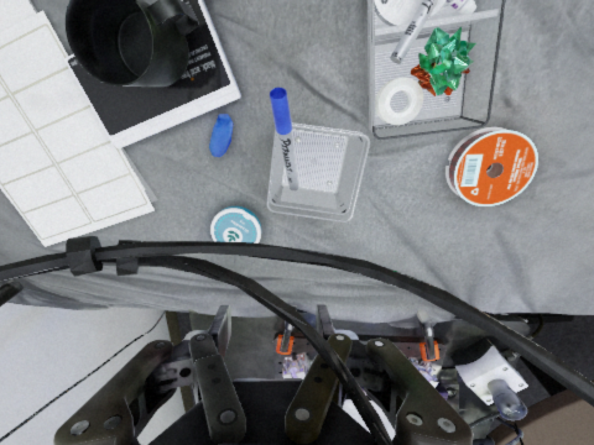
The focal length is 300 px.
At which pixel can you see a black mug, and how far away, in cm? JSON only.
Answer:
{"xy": [152, 56], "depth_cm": 26.7}

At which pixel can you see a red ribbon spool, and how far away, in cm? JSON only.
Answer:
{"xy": [467, 176], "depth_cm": 40.2}

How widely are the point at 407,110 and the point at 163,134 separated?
0.327 metres

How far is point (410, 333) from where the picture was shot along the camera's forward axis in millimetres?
542

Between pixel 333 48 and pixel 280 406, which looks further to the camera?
pixel 333 48

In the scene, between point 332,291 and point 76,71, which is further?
point 332,291

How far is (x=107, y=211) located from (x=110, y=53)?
24.1 centimetres

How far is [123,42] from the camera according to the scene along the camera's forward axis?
0.325 meters

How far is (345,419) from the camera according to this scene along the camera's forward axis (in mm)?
108

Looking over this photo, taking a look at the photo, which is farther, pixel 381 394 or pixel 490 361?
pixel 490 361

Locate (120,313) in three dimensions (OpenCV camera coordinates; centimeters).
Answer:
(-61.6, 31.6, 100.3)

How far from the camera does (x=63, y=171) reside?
1.416 feet

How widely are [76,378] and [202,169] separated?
2.630 ft

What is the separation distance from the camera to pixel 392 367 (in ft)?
0.432

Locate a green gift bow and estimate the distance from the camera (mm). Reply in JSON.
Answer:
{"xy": [439, 40], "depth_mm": 336}

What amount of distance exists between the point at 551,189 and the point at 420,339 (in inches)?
12.05

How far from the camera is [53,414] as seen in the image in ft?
2.401

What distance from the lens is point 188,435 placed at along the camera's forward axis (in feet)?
0.323

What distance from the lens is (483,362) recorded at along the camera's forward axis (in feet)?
1.673

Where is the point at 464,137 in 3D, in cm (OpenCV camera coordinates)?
(22.0, -11.2, 40.7)
